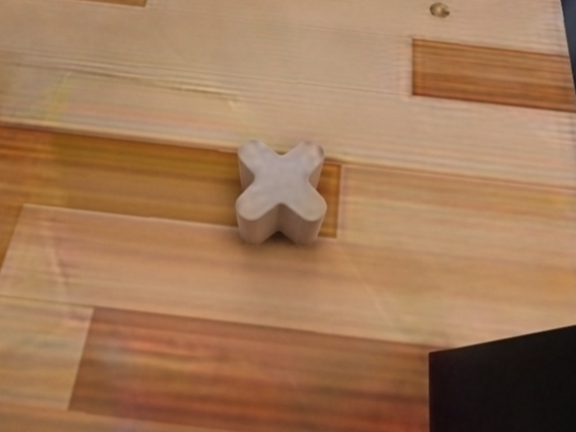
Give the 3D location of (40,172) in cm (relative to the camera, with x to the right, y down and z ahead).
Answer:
(-8.5, -1.5, 14.8)

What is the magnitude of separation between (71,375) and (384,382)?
0.09 metres

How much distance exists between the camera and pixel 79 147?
0.500 ft

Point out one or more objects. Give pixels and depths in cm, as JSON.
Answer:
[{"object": "wooden x-shaped block", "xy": [267, 196], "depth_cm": 12.2}]

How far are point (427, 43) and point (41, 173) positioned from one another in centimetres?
15.4

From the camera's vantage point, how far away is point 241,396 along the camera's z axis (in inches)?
4.98

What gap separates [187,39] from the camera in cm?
17.2

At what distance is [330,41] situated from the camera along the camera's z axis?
175 millimetres

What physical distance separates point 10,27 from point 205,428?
6.55 inches

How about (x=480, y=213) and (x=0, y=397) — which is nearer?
(x=0, y=397)

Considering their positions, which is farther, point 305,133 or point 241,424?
point 305,133

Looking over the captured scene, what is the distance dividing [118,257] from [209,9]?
0.11 metres

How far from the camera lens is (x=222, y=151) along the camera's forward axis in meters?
0.15

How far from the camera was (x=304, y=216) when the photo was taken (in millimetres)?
120

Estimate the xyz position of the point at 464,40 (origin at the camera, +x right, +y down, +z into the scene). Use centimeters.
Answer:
(7.2, -7.1, 17.8)

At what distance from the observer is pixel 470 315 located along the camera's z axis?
13.8 centimetres

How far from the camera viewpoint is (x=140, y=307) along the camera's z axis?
134mm
